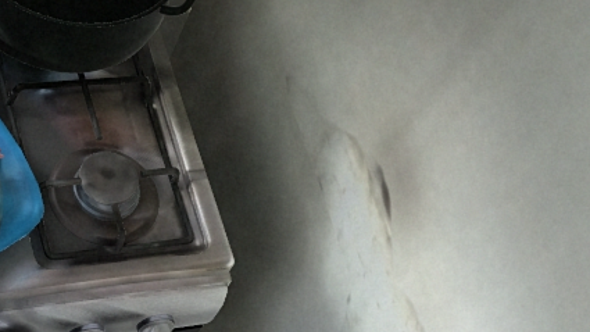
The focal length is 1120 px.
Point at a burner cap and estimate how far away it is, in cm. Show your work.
Pixel: (114, 171)
Opposite edges: (88, 157), (130, 199)
Span in pixels = √((130 - 88)² + (199 - 157)²) = 59 px
Real span ≈ 6.7 cm
Depth = focal length · real span / span in pixels = 1120 · 6.7 / 59 = 127.2 cm
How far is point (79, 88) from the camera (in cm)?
132.3
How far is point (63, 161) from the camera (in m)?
1.264
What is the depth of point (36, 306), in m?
1.189
